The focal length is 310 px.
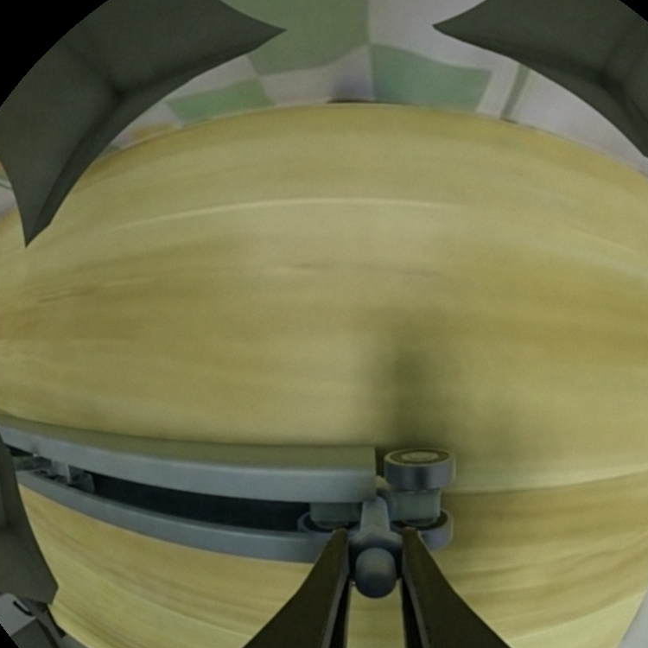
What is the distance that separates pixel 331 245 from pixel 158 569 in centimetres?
27.5

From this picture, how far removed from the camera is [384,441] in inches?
6.25

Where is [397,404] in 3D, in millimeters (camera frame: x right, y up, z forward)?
(40, -44, 161)

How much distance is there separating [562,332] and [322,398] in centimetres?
15.6

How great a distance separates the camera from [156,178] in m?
0.217

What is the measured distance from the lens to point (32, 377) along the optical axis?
0.214 metres

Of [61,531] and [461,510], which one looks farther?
[61,531]

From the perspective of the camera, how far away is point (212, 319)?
0.186m

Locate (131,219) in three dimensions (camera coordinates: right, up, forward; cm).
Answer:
(-16.0, 9.0, 21.4)

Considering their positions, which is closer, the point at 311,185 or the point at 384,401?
the point at 384,401

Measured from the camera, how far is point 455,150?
0.183 meters

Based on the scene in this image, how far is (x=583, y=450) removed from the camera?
0.136 meters

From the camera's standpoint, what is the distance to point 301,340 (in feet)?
0.574

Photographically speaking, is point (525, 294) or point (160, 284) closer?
point (525, 294)

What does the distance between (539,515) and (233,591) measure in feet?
0.725

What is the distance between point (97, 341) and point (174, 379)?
0.089m

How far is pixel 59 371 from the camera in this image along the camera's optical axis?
0.206 metres

